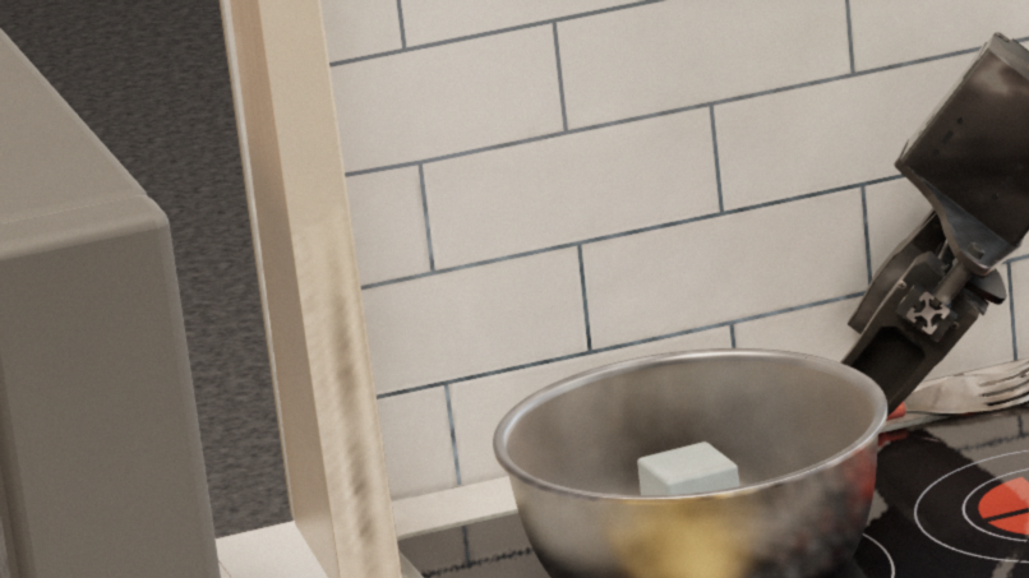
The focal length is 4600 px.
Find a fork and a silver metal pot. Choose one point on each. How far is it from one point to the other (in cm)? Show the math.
Fork: pixel (954, 388), depth ~ 150.9 cm
Silver metal pot: pixel (590, 486), depth ~ 143.0 cm
Difference in the image plane ~ 12.3 cm
Depth difference = 150.9 - 143.0 = 7.9 cm
Distance = sqrt(difference in the image plane**2 + depth difference**2) = sqrt(12.3**2 + 7.9**2) = 14.6 cm
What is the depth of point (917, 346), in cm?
144.4
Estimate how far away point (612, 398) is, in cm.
143.1
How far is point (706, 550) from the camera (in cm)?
133.8
